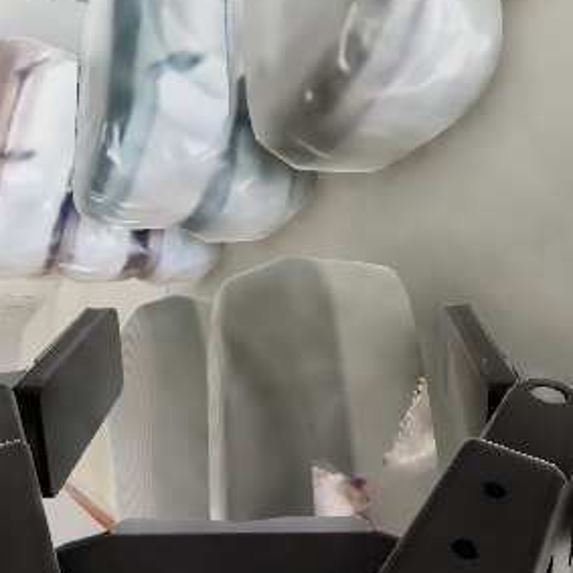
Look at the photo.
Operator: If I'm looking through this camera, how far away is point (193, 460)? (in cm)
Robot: The depth is 22.2 centimetres.
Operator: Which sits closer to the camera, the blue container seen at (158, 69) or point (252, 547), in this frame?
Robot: Point (252, 547) is closer to the camera.
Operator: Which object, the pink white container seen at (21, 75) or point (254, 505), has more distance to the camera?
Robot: It would be the pink white container seen at (21, 75).
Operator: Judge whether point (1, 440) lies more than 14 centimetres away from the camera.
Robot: Nope
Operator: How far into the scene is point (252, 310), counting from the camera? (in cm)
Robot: Roughly 12.3 centimetres from the viewpoint.
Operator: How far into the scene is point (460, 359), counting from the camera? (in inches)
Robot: About 4.3 inches.
